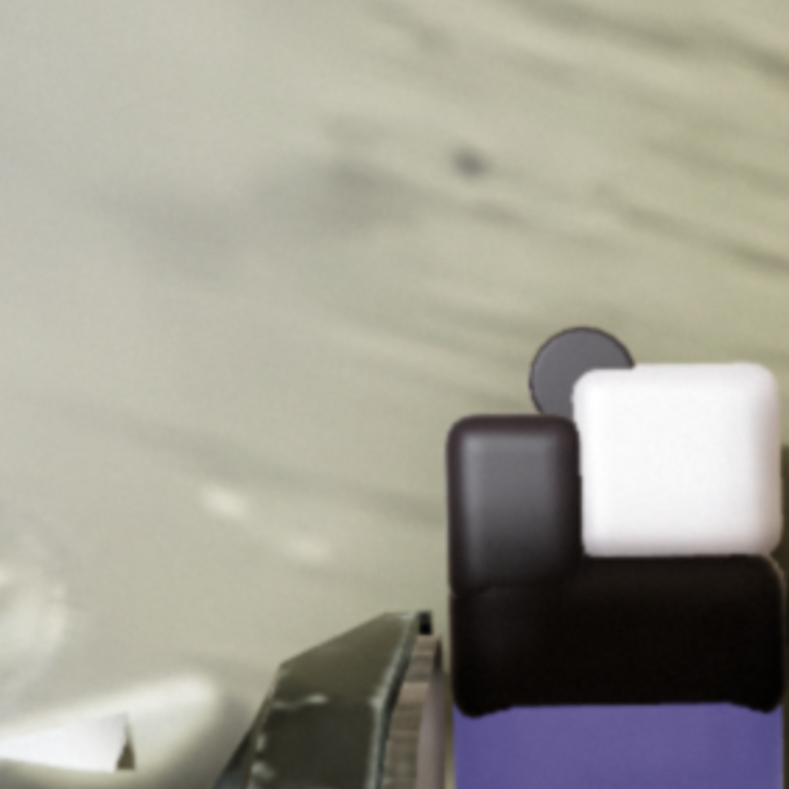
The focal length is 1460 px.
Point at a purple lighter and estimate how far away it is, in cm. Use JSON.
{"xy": [661, 726], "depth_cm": 9.4}
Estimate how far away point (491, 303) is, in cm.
13.0
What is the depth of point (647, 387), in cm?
9.5
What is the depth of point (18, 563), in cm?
12.5
